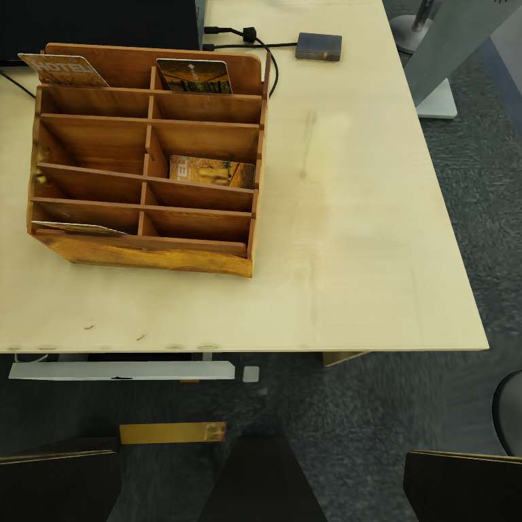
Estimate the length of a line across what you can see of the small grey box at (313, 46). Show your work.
Actual span ~ 6.8 cm
Opposite edges: (297, 45), (341, 48)
Apparent span = sqrt((341 - 297)**2 + (48 - 45)**2) = 44 px
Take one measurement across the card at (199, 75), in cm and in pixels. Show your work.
Actual span ~ 5.4 cm
Opposite edges: (163, 74), (229, 77)
Apparent span = sqrt((229 - 163)**2 + (77 - 74)**2) = 66 px
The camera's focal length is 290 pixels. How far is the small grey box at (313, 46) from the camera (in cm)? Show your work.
Distance from the camera = focal length * actual span / apparent span = 290 * 6.8 / 44 = 44.8 cm
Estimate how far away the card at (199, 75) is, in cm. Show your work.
Distance from the camera = focal length * actual span / apparent span = 290 * 5.4 / 66 = 23.7 cm
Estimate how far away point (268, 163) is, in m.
0.38
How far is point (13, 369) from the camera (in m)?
0.29
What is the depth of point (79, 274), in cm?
31.5
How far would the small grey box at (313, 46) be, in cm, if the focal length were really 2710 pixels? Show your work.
Distance from the camera = focal length * actual span / apparent span = 2710 * 6.8 / 44 = 418.8 cm
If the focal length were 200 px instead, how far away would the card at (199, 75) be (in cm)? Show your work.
Distance from the camera = focal length * actual span / apparent span = 200 * 5.4 / 66 = 16.4 cm
